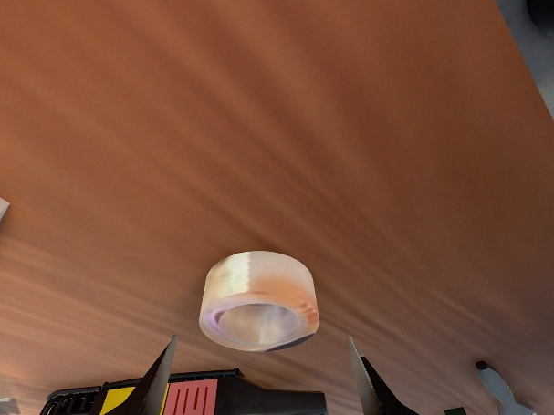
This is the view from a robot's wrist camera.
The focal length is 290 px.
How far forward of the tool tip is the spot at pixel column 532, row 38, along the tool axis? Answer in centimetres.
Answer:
24.4 centimetres
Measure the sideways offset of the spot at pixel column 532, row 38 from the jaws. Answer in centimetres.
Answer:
27.0 centimetres right
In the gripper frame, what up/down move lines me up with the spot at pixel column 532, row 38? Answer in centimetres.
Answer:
12.6 centimetres up
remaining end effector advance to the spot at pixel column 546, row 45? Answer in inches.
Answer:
9.7 inches
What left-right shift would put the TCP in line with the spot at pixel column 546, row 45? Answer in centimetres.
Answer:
28.7 centimetres right
